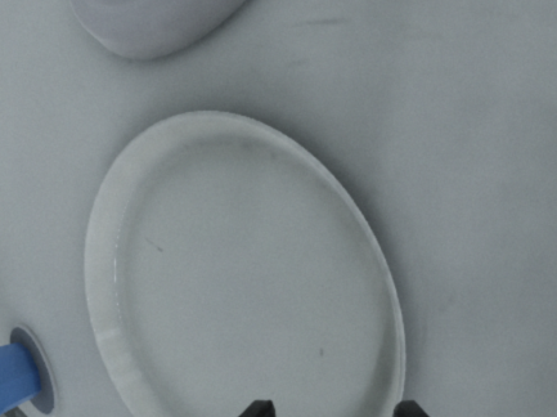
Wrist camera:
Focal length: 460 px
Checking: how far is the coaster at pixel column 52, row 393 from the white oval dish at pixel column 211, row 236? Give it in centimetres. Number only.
24.5
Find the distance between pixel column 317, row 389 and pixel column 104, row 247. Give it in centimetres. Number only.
14.0
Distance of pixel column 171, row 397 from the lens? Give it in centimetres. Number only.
24.2
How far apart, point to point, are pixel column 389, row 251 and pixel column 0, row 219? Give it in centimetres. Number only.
34.7
